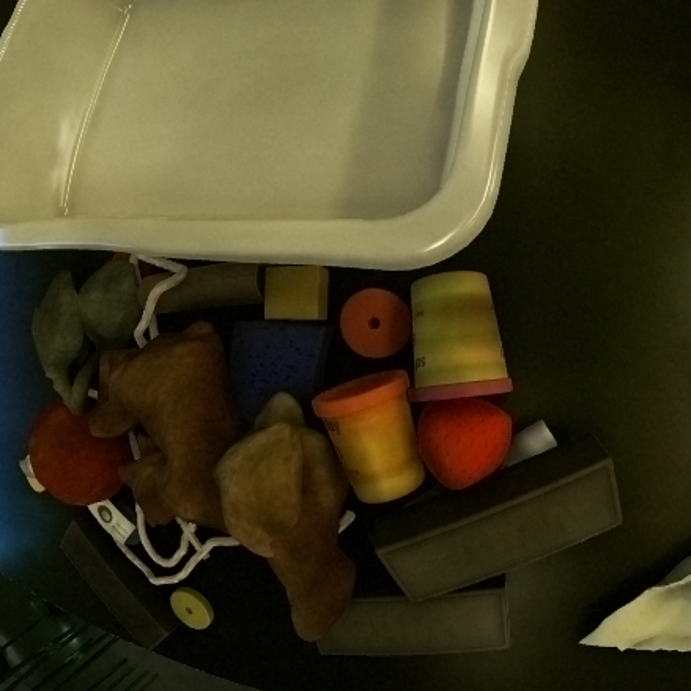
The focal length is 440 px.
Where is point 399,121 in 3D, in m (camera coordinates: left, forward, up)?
(-0.029, 0.234, 0.132)

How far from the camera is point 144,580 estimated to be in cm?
30.8

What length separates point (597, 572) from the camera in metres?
0.212

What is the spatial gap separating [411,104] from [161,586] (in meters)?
0.402

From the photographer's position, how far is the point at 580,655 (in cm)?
21.3

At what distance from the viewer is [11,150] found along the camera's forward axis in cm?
25.4

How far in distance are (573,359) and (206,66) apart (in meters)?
0.315

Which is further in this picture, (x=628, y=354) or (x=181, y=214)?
(x=181, y=214)

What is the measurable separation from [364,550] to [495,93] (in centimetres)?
25.3

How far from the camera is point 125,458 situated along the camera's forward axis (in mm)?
281

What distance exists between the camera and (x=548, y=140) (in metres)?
0.214

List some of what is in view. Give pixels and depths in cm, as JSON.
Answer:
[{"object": "white plastic tub", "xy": [230, 92], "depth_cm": 26.6}, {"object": "dark grey block", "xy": [523, 507], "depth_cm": 18.6}]

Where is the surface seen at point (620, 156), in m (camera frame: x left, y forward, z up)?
(-0.152, 0.201, 0.114)

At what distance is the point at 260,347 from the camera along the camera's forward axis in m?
0.253

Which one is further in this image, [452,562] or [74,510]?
[74,510]

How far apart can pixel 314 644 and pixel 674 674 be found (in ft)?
0.923

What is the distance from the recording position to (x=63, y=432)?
254 millimetres

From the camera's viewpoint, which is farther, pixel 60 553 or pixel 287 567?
pixel 60 553
